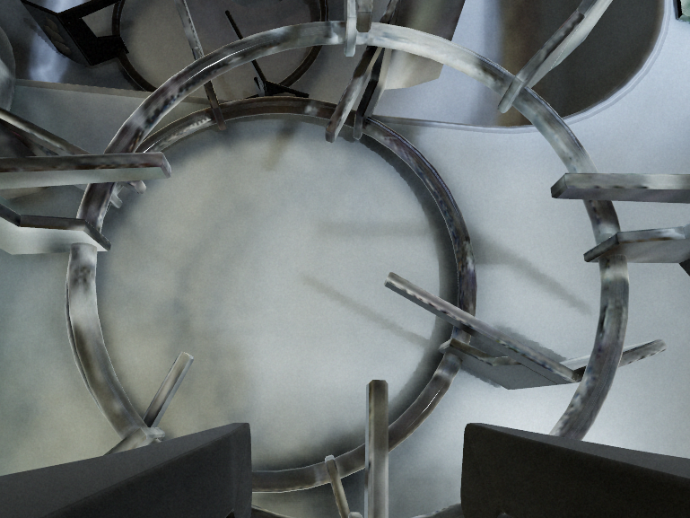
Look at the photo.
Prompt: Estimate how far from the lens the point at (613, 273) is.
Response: About 13.1 cm from the camera.

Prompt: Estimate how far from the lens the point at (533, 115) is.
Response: About 14.8 cm from the camera.

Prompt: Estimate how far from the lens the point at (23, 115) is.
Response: About 20.1 cm from the camera.

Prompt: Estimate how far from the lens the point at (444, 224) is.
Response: About 19.3 cm from the camera.

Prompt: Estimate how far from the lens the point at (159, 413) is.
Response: About 11.9 cm from the camera.

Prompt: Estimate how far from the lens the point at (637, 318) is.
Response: About 18.4 cm from the camera.

